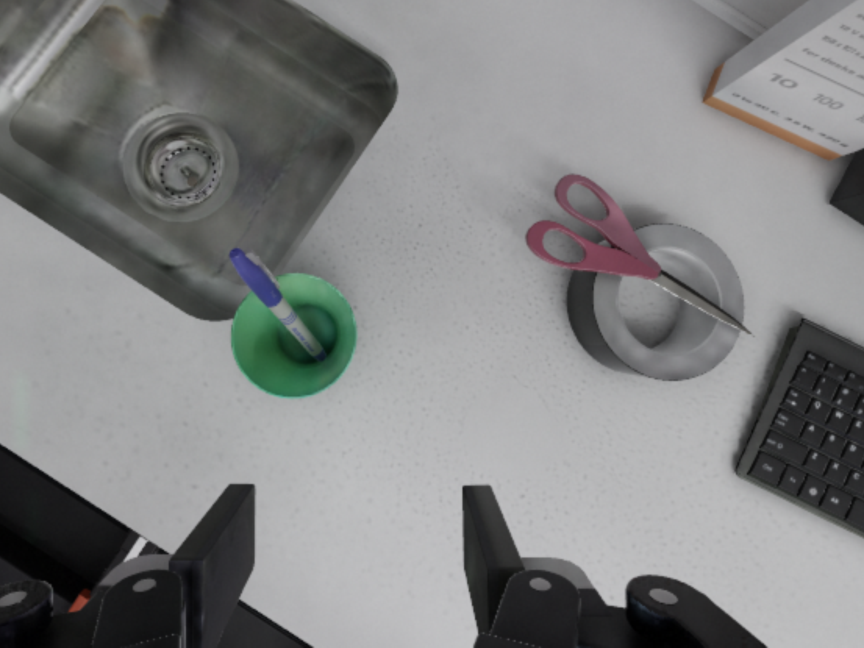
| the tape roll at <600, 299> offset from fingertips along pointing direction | 24 cm |
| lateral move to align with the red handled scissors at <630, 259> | 18 cm to the right |
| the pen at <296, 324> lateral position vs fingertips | 6 cm to the left |
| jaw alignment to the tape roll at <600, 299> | 16 cm to the right; 4 cm up |
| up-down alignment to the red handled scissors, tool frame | 7 cm up |
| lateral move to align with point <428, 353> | 4 cm to the right |
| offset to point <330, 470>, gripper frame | 4 cm to the left; 9 cm down; 26 cm forward |
